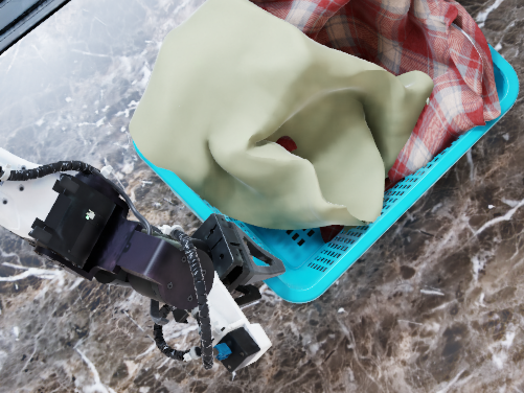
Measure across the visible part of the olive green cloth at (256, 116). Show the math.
Physical size: about 27.3 cm
Edge pixels: (151, 73), (388, 170)
Size in pixels = sqrt((388 - 151)^2 + (170 - 73)^2) = 256 px
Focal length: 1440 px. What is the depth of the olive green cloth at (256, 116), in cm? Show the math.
Depth = focal length * physical size / size in pixels = 1440 * 27.3 / 256 = 153.6 cm
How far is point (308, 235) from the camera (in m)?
1.602
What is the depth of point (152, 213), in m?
1.596
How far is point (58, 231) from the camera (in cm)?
127.8
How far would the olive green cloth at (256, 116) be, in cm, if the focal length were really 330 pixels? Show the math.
Depth = focal length * physical size / size in pixels = 330 * 27.3 / 256 = 35.2 cm
